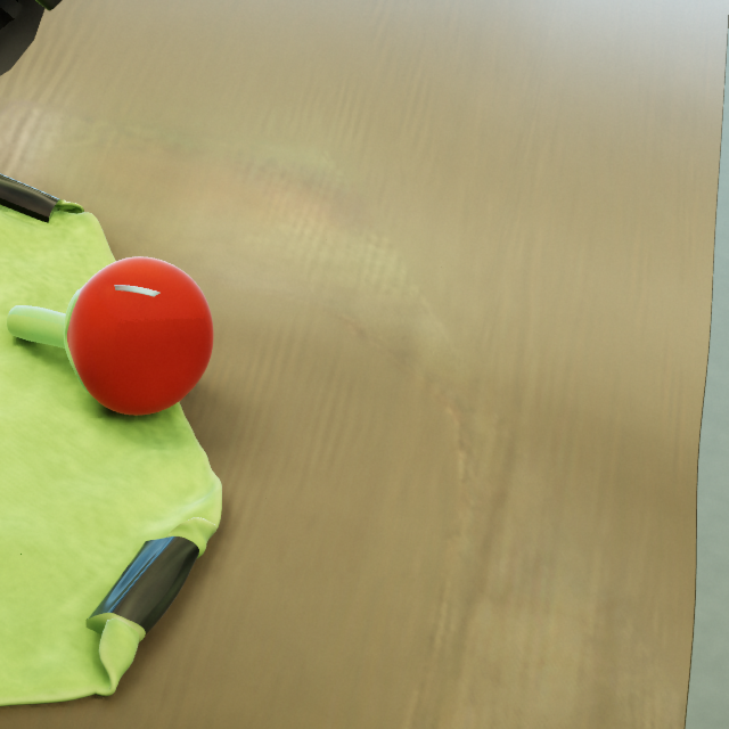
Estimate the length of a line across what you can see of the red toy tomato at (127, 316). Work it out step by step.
True size ~ 4.9 cm
Opposite edges: (78, 379), (169, 263)
Size in the image = sqrt((169 - 78)**2 + (379 - 263)**2) = 147 px
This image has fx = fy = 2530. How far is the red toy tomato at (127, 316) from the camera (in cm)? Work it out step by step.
Distance from the camera = focal length * true size / size in the image = 2530 * 4.9 / 147 = 84.3 cm
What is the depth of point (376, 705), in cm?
76.7
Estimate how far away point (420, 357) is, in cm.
91.8
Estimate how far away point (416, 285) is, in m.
0.956
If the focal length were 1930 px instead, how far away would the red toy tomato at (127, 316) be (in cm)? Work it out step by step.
Distance from the camera = focal length * true size / size in the image = 1930 * 4.9 / 147 = 64.3 cm
